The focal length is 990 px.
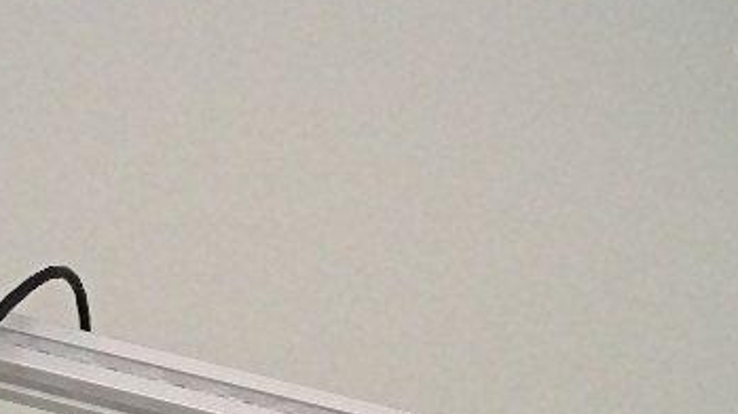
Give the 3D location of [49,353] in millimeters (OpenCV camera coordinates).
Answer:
(-101, 47, 305)

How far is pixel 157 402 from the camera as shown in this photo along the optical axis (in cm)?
29.6

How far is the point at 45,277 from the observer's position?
11.71 inches

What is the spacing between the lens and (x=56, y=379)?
294mm

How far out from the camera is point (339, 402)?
0.311 metres

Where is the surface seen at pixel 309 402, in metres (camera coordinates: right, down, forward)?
(-0.019, 0.061, 0.308)

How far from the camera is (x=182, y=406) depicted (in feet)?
0.970

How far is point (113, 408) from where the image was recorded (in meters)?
0.306

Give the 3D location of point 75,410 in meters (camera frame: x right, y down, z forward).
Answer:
(-0.092, 0.064, 0.303)

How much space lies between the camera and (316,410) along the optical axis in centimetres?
31.2

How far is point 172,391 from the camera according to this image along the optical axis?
29.8cm

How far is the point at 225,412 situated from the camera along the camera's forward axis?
29.7cm

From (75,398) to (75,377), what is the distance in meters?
0.015

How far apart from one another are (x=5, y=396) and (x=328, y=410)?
102mm
